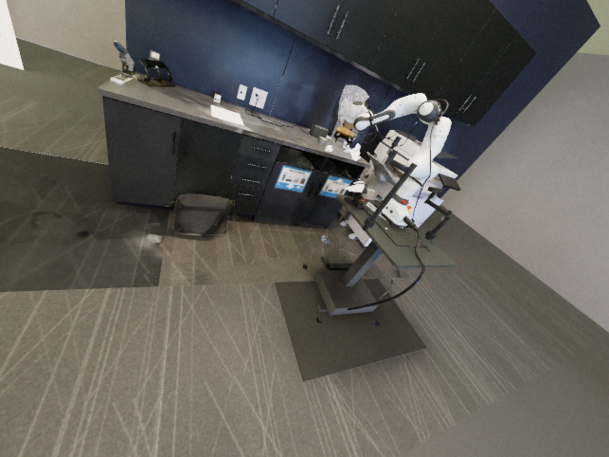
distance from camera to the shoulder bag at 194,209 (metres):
1.66
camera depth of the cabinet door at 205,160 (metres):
1.54
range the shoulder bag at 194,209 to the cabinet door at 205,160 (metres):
0.39
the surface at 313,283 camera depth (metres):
1.88
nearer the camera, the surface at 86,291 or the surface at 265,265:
surface at 86,291
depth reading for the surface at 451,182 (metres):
2.27
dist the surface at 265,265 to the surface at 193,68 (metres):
1.67
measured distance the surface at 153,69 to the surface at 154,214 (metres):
1.11
